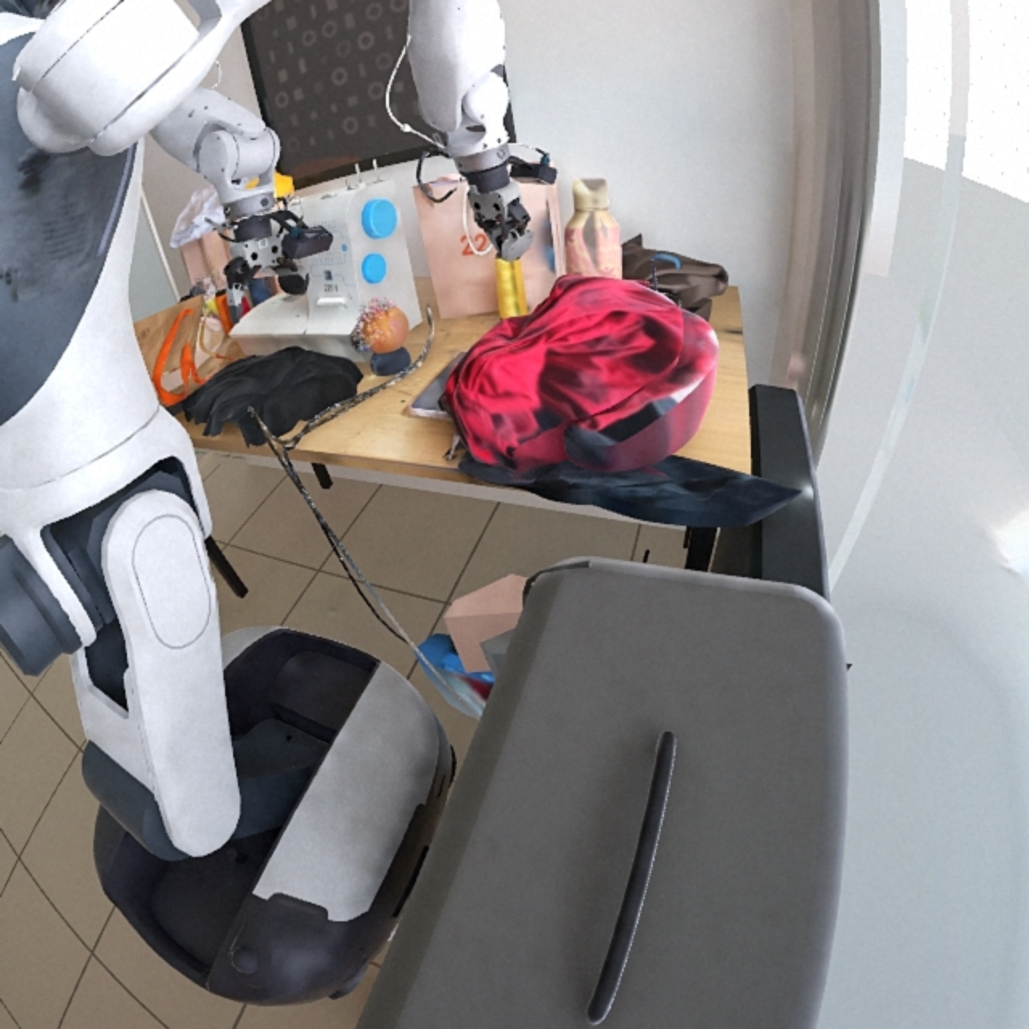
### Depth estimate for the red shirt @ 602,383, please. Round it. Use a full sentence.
The z-distance from the camera to the red shirt @ 602,383 is 49 centimeters.

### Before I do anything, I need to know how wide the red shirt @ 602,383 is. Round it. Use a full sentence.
Edge to edge, the red shirt @ 602,383 spans about 29 centimeters.

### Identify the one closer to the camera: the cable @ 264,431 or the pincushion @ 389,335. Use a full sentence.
Of the cable @ 264,431 and the pincushion @ 389,335, the lower depth value goes to the cable.

